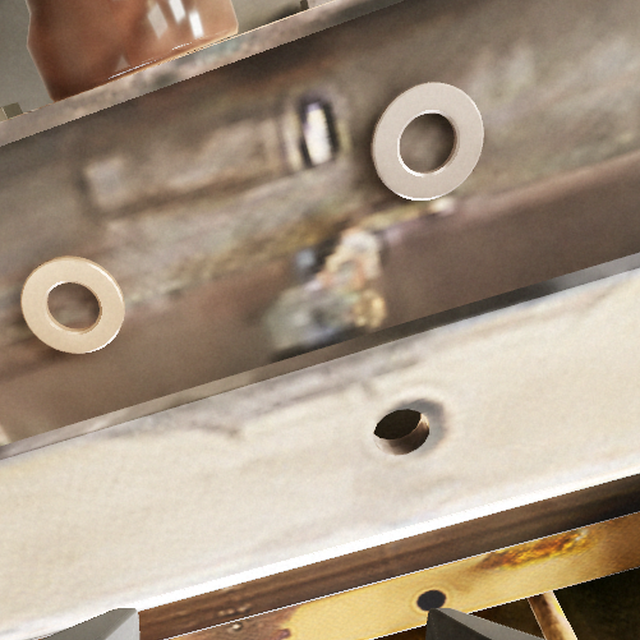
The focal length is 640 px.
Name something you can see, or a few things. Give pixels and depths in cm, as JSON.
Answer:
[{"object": "brass washer", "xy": [50, 276], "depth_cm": 13.8}, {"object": "steel washer", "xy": [442, 93], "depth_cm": 13.6}]

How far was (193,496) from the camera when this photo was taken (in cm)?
11.0

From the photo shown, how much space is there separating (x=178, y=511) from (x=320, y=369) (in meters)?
0.04

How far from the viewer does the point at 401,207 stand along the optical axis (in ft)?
0.48

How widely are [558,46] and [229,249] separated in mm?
78

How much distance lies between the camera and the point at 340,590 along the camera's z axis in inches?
12.53

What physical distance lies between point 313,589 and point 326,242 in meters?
0.23

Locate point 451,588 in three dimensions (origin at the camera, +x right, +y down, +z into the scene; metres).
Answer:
(0.069, 0.142, 0.337)

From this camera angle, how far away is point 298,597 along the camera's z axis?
1.038ft

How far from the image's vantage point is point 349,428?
4.28 inches

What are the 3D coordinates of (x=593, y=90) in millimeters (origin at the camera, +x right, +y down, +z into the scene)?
(55, -47, 143)

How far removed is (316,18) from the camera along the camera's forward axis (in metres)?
0.13

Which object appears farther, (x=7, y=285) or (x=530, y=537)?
(x=530, y=537)

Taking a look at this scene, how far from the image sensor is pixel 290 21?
12.8 cm

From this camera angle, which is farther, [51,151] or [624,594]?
[624,594]

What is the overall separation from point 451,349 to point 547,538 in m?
0.27

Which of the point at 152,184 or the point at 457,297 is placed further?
the point at 457,297

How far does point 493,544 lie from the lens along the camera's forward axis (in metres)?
0.32
